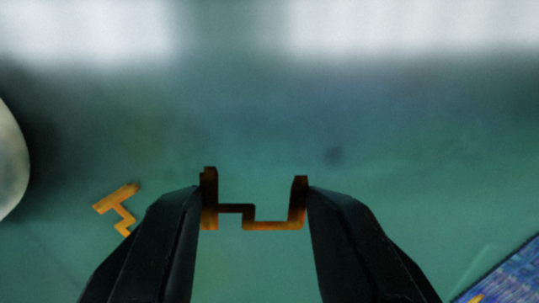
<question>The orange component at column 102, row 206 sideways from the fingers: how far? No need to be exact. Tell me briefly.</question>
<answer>7 cm left, more or less.</answer>
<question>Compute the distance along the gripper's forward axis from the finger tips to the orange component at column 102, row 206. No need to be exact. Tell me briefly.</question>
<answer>4 cm.</answer>
